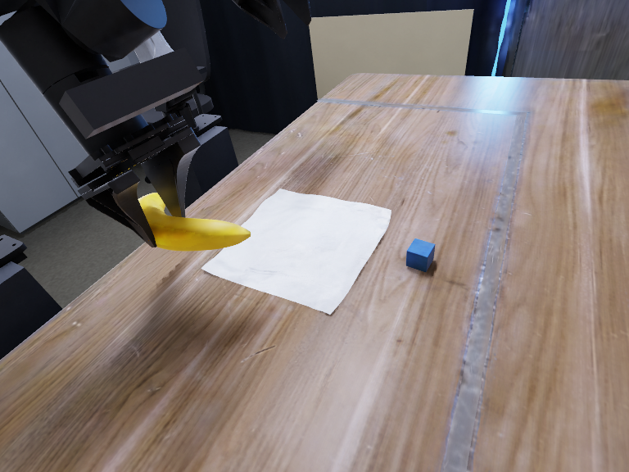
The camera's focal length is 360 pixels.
### Guess how far the yellow toy banana at pixel <178, 240> is from the lens. Give it in centimetres.
about 35.8 cm

### Judging from the image, how far is the yellow toy banana at pixel <178, 240> from the point at <198, 209>, in centimetres?
about 24.8 cm

### Please tell me the depth of the blue block at pixel <425, 251> as seen from the camera. Give it in centimetres.
about 41.7 cm

### What is the distance between the camera and the point at <531, 215>, in centimetres?
about 47.9 cm

### Depth reading at the white sheet at pixel <327, 245>, in centimetres?
about 48.3 cm

